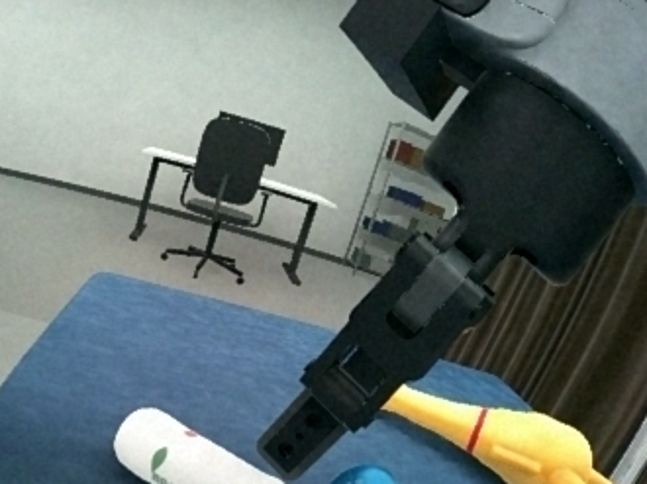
The distance between the lens and the yellow rubber chicken at <542, 465> is 36 cm.
The estimated depth of the spot at pixel <377, 310> from the camera is 14 cm.
The camera depth at the spot at pixel <579, 181> is 15 cm.
The range from the camera to the spot at pixel <538, 206> is 15 cm.
From the viewpoint of this photo, the spot at pixel <544, 77> is 15 cm away.
Relative to the spot at pixel <389, 341>, the spot at pixel <485, 451> is further back by 25 cm.
